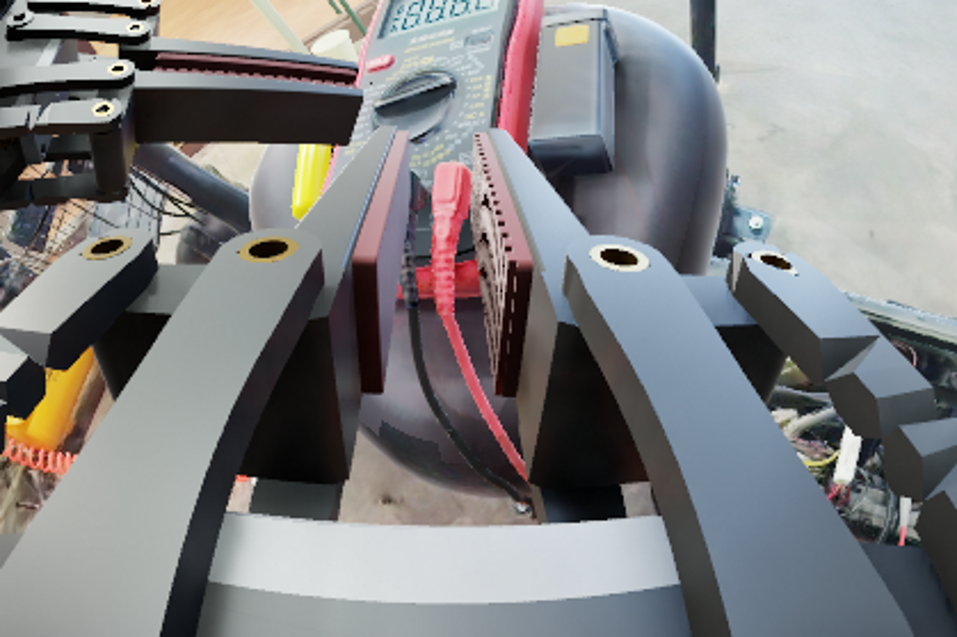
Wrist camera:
Q: Is the red lead plug located at 446,222 less than 8 cm from where the fingers end?
A: yes
Q: Is the small dark grey box located at 583,122 less than 4 cm from where the fingers end?
A: no
Q: Is the point at 494,44 less than 20 cm from where the fingers end?
A: yes
Q: Is the point at 199,138 less than 20 cm from where the fingers end?
A: yes
Q: Is the point at 414,46 less than 30 cm from where the fingers end?
A: yes
